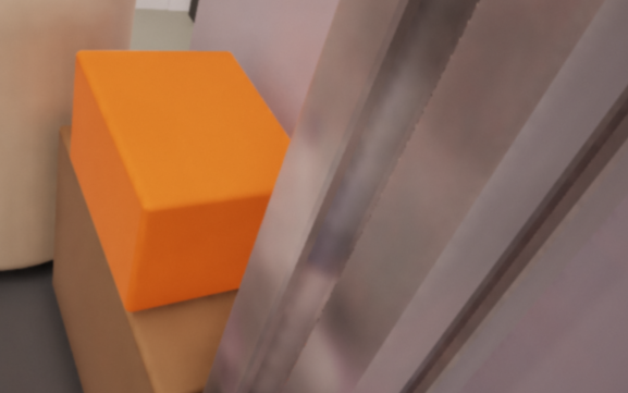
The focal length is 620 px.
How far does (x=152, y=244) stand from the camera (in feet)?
0.404

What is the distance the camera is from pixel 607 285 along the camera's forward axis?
3.51 inches

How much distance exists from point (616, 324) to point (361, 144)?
0.047 meters

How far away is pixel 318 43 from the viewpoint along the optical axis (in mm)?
146

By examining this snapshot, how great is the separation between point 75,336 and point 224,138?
9.7cm

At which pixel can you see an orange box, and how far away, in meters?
(140, 118), 0.134 meters

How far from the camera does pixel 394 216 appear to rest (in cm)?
6.5

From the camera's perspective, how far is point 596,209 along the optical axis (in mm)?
71

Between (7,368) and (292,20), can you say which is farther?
(7,368)

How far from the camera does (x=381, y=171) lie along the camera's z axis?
8.0 centimetres

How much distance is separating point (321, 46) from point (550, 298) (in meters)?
0.079

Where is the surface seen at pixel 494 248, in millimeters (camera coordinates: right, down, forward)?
(19, 6, 65)

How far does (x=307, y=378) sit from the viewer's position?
0.086 meters

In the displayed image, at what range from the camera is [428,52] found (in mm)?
69

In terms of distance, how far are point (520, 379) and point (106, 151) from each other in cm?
9.4

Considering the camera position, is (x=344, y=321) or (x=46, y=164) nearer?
(x=344, y=321)

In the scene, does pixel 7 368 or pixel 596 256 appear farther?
pixel 7 368

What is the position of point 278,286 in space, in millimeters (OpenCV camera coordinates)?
(-5, 13, 90)
